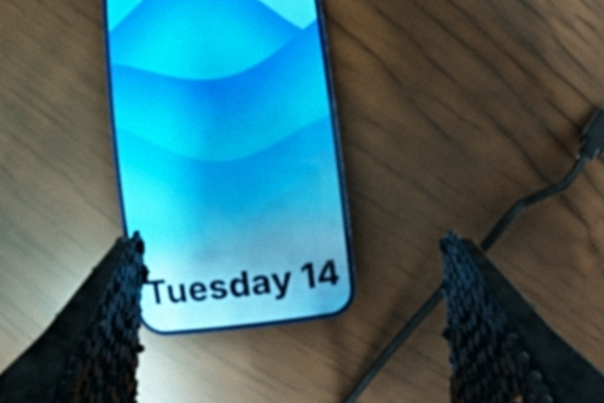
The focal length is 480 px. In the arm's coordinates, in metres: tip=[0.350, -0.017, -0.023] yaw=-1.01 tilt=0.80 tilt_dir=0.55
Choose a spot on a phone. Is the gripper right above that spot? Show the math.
Phone: pixel (219, 140)
Going straight down, the gripper lands at: (287, 232)
Gap right in the image ≈ -0.023 m
Gap up in the image ≈ 0.030 m
Image right, in the arm's axes = (cos(yaw), sin(yaw)) = (cos(-1.01), sin(-1.01)) = (0.532, -0.847)
Image up, in the arm's axes = (-sin(yaw), cos(yaw)) = (0.847, 0.532)
Move = gap right × image right + gap up × image up = -0.023 × (0.532, -0.847) + 0.030 × (0.847, 0.532) = (0.013, 0.035) m
New position = tip + move = (0.350, -0.017) + (0.013, 0.035) = (0.363, 0.018) m
Distance to move = √(0.013² + 0.035²) = 0.037 m
Lined up (within 0.02 m)? 0.037 ≥ 0.02, so no
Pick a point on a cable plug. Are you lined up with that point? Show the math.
Cable plug: pixel (603, 125)
Going straight down, the gripper lands at: (287, 232)
Gap right in the image ≈ 0.122 m
Gap up in the image ≈ 0.037 m
Image right, in the arm's axes = (cos(yaw), sin(yaw)) = (cos(-1.01), sin(-1.01)) = (0.532, -0.847)
Image up, in the arm's axes = (-sin(yaw), cos(yaw)) = (0.847, 0.532)
Move = gap right × image right + gap up × image up = 0.122 × (0.532, -0.847) + 0.037 × (0.847, 0.532) = (0.096, -0.084) m
New position = tip + move = (0.350, -0.017) + (0.096, -0.084) = (0.446, -0.101) m
Distance to move = √(0.096² + (-0.084)²) = 0.128 m
Lined up (within 0.02 m)? 0.128 ≥ 0.02, so no
